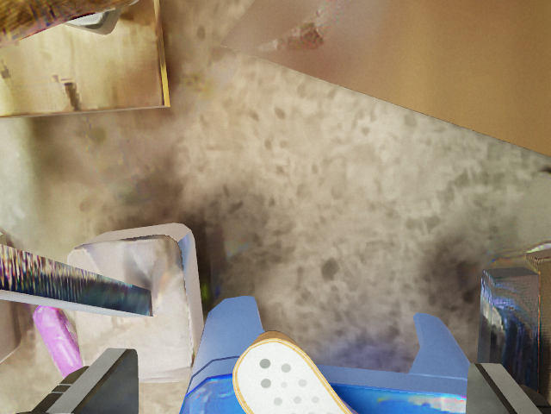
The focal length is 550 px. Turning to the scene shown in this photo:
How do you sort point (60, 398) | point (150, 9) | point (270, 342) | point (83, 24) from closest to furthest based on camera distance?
point (60, 398)
point (270, 342)
point (83, 24)
point (150, 9)

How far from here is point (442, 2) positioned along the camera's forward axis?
58.1cm

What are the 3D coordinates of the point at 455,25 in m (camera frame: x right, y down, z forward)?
(0.191, -0.192, 0.583)

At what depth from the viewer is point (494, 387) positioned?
12.2 cm

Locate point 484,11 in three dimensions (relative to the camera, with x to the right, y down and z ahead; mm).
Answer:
(220, -205, 581)

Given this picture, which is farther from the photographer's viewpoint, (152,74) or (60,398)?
(152,74)

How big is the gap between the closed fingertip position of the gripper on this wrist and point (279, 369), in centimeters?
24.4

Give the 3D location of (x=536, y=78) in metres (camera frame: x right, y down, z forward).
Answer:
(0.278, -0.137, 0.588)

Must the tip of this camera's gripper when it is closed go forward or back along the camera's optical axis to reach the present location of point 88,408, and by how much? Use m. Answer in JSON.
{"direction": "back", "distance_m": 0.036}

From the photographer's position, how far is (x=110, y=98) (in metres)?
0.582

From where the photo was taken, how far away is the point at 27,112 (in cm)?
58.6

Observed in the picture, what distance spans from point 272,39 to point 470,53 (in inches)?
8.31

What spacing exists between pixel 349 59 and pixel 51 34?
0.314 m

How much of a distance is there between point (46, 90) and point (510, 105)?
49.4 centimetres

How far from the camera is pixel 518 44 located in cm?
58.4

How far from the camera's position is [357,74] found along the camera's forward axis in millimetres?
592

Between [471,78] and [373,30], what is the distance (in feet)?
0.382

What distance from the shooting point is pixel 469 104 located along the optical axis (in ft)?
1.945

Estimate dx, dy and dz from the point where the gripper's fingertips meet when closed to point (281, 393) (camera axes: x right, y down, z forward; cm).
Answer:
(-0.3, 8.4, 23.8)

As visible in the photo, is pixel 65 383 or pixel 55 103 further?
pixel 55 103

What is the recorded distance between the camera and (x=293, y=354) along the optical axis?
38.0cm

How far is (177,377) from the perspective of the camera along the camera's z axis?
0.560m

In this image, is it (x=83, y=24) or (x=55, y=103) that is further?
(x=55, y=103)

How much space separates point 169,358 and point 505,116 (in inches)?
17.15

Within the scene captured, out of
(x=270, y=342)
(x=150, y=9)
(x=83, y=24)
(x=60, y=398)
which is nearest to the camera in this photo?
(x=60, y=398)

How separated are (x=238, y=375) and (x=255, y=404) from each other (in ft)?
0.080

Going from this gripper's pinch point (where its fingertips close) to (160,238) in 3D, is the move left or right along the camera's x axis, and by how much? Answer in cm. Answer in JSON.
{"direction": "left", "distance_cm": 12.0}
